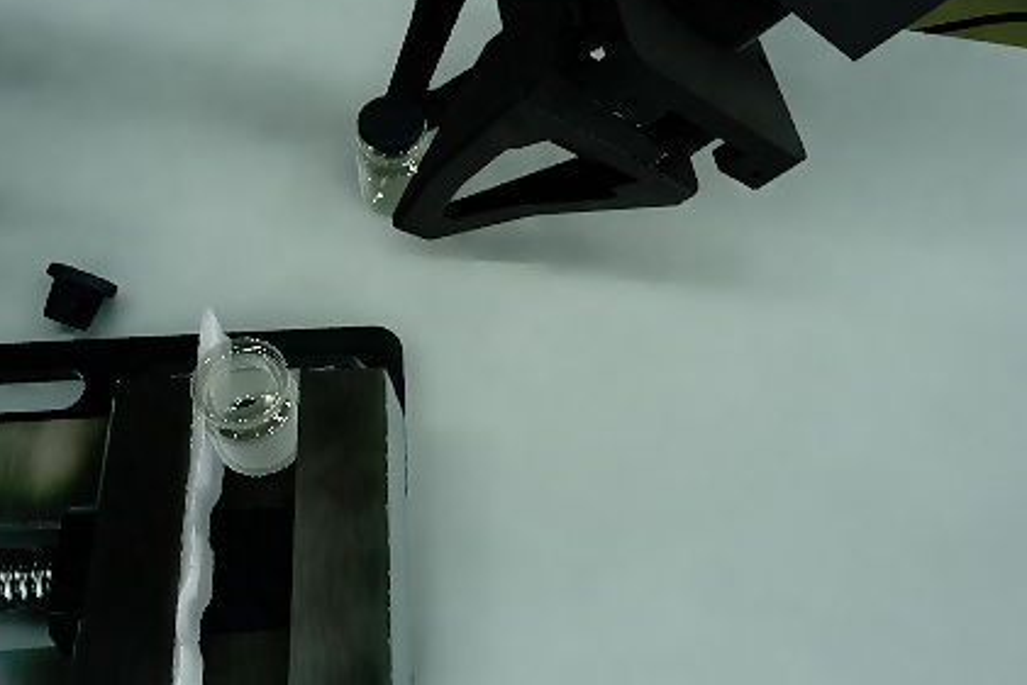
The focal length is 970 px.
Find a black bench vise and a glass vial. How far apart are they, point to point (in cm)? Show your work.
Black bench vise: pixel (47, 476), depth ≈ 21.9 cm
Glass vial: pixel (237, 405), depth ≈ 22.9 cm
Difference across the image ≈ 4.3 cm
Depth difference = 22.9 - 21.9 = 1.0 cm
Total distance = √(difference across the image² + depth difference²) = √(4.3² + 1.0²) = 4.4 cm
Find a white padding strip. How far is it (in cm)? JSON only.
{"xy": [189, 664], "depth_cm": 18.8}
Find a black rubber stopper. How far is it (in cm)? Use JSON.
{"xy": [69, 286], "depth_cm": 25.8}
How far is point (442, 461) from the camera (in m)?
0.252
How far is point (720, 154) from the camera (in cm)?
21.7
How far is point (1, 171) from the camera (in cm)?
29.6
